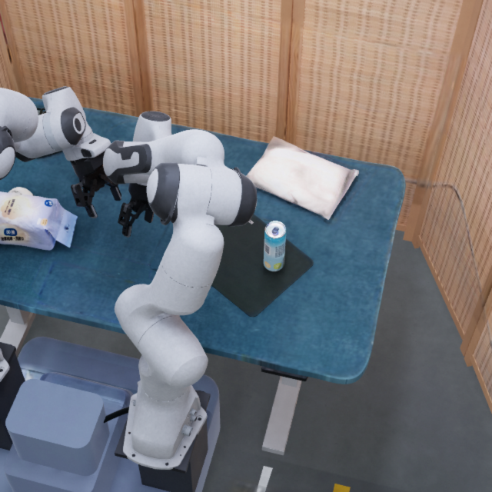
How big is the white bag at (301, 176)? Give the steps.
Actual size ~ 26.1 cm
Edges: (260, 158), (344, 195)
Size in pixels = sqrt((344 - 260)**2 + (195 - 158)**2) = 92 px
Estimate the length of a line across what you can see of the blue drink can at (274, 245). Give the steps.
Actual size ~ 5.2 cm
Edges: (264, 245), (285, 246)
Size in pixels = sqrt((285 - 264)**2 + (246 - 245)**2) = 21 px
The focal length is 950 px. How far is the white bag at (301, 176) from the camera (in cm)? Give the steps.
Depth = focal length * actual size / size in pixels = 950 * 26.1 / 92 = 269.5 cm
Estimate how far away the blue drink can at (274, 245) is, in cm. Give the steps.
Depth = focal length * actual size / size in pixels = 950 * 5.2 / 21 = 235.2 cm
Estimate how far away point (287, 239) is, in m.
2.559
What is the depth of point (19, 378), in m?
2.461
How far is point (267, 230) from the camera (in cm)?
239.4
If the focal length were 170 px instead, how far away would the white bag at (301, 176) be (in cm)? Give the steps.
Depth = focal length * actual size / size in pixels = 170 * 26.1 / 92 = 48.2 cm
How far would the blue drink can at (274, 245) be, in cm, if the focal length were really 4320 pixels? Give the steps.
Depth = focal length * actual size / size in pixels = 4320 * 5.2 / 21 = 1069.7 cm
